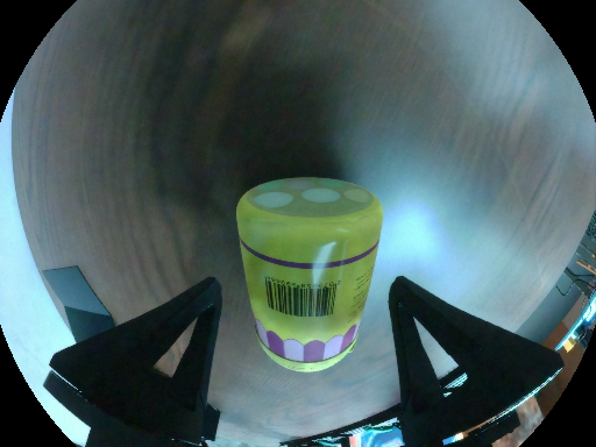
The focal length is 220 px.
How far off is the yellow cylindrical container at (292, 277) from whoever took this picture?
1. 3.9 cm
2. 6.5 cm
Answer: 2
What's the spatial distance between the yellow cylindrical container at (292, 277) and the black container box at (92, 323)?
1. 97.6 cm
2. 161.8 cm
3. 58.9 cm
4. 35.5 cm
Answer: 4
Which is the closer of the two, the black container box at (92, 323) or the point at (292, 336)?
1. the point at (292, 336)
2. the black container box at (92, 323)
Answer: 1
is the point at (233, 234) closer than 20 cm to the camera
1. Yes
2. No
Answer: 1
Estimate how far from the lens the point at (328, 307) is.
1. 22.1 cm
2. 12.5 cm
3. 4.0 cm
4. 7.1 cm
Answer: 4
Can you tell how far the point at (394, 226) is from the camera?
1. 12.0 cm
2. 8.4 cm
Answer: 1
